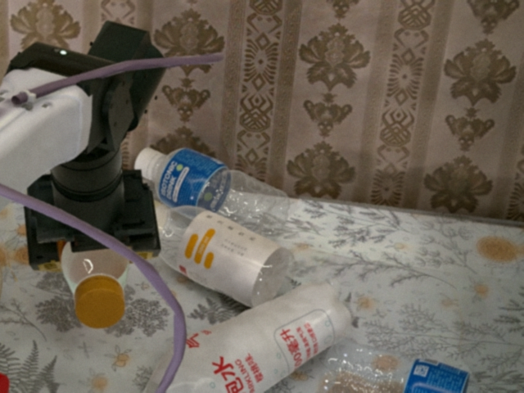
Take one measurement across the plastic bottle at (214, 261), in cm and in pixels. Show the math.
Physical size ≈ 6.5 cm
Endpoints: (203, 285), (234, 222)
Size in pixels = √((234 − 203)² + (285 − 222)²) = 70 px
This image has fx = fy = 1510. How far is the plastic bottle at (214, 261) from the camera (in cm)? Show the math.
Depth = focal length × physical size / size in pixels = 1510 × 6.5 / 70 = 140.2 cm
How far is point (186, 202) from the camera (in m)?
1.465
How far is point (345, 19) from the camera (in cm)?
143.7
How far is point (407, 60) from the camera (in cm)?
145.7
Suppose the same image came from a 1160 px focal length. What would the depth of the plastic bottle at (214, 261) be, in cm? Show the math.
Depth = focal length × physical size / size in pixels = 1160 × 6.5 / 70 = 107.7 cm
